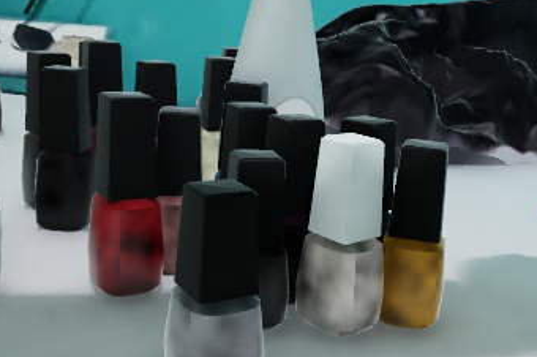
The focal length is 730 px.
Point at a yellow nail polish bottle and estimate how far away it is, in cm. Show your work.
Location: (420, 277)
Edges: (410, 328), (414, 240)
Size in pixels = sqrt((414 - 410)^2 + (328 - 240)^2) = 88 px
True size ≈ 3.3 cm
Distance = focal length * true size / size in pixels = 730 * 3.3 / 88 = 27.4 cm
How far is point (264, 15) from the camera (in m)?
0.342
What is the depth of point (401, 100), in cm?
48.2
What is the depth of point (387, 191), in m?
0.290
